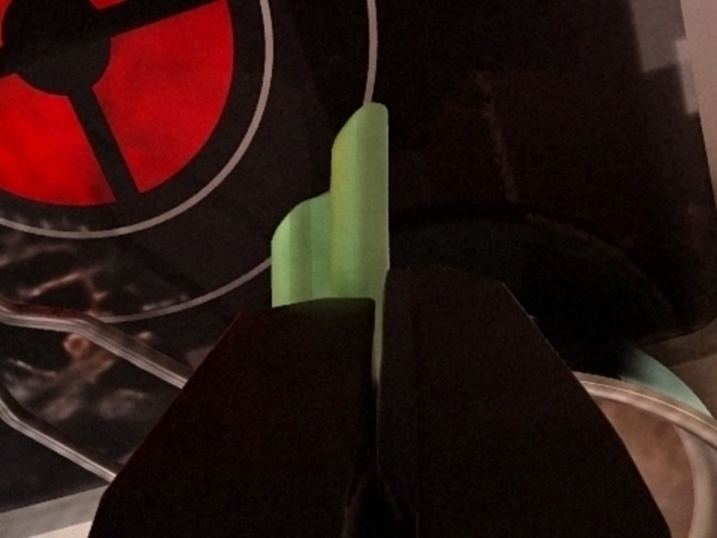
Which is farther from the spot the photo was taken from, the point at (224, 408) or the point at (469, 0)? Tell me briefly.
The point at (469, 0), I'd say.
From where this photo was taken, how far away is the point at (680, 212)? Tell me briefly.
Maybe 0.143m.
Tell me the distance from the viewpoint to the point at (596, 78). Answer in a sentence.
It's about 0.134m away.
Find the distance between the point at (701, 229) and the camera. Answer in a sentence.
It's about 0.144m away.
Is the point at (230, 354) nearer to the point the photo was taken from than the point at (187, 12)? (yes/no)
Yes.
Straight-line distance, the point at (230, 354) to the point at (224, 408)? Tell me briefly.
Approximately 0.009m.
